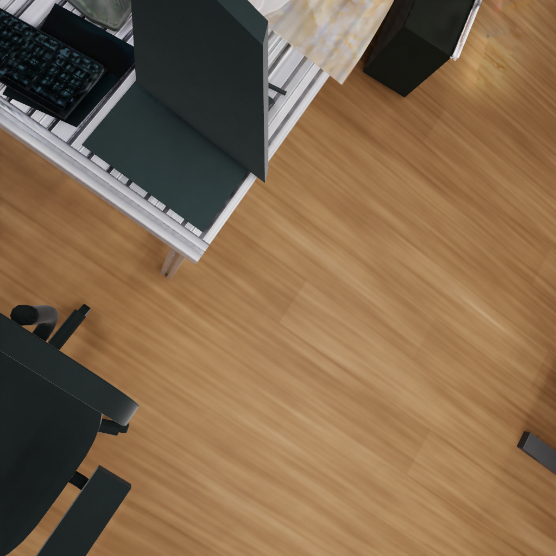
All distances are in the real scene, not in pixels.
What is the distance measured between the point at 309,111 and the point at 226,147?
3.274 ft

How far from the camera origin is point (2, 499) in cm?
103.6

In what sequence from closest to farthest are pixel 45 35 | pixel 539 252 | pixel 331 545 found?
pixel 45 35 → pixel 331 545 → pixel 539 252

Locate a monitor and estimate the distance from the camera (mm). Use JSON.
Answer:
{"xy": [199, 95], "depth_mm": 803}

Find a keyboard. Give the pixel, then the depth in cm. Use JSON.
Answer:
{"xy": [24, 63], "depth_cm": 84.6}

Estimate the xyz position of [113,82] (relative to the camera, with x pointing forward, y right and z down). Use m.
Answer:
(0.903, -0.297, -0.354)

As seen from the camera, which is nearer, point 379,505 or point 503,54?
point 379,505

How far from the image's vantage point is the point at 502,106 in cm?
205.7

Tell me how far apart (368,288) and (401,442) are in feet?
1.861

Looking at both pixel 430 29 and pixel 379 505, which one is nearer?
pixel 430 29

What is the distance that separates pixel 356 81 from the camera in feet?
6.190

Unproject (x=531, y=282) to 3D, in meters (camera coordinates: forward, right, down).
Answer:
(2.018, 1.027, 0.016)

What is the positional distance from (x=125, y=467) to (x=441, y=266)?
4.330ft

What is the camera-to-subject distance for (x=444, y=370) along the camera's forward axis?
6.157 feet

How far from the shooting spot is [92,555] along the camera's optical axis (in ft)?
4.935

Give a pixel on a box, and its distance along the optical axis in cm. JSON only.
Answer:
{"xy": [421, 43], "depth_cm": 164.0}

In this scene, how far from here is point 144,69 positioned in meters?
0.839

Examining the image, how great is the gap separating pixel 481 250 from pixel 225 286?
3.375ft

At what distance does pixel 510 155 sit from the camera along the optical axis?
2046mm

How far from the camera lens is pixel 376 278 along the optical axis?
183.6 centimetres
